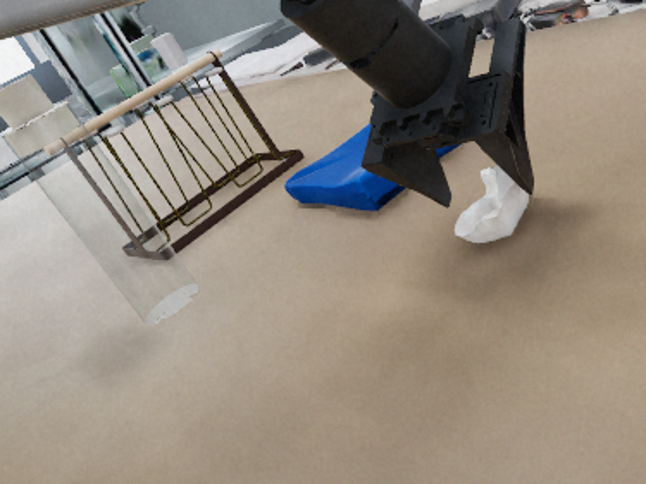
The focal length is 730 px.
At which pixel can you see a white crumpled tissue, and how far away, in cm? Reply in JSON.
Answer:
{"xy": [507, 193], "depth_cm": 51.7}

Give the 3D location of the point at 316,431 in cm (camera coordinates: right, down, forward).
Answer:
(0.2, 11.2, 47.1)

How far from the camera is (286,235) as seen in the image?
792 mm

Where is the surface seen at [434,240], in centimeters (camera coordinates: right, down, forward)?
(9.6, -0.2, 60.0)

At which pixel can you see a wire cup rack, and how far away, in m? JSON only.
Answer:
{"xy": [288, 155], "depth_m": 1.029}

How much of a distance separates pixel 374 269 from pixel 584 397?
10.66 inches

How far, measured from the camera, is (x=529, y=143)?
663 mm

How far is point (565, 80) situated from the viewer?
757 mm

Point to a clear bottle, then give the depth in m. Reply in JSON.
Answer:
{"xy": [164, 281], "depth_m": 0.742}

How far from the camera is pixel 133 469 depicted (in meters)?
0.555

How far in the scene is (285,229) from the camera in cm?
80.8

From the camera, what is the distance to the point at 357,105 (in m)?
1.124

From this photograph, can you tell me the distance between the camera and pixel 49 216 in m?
1.572

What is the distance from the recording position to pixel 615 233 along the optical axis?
1.527 feet
